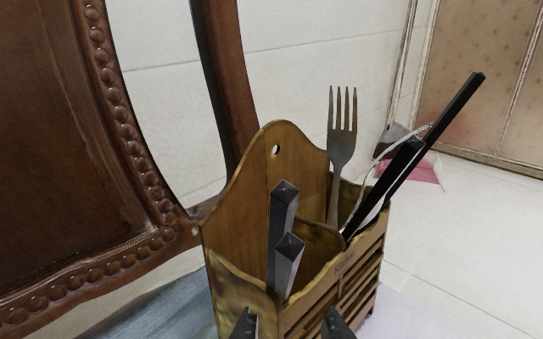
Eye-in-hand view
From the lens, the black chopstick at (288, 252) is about 10cm away.
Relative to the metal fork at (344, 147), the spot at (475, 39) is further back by 111cm.
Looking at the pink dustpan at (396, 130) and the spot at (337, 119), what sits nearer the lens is the spot at (337, 119).
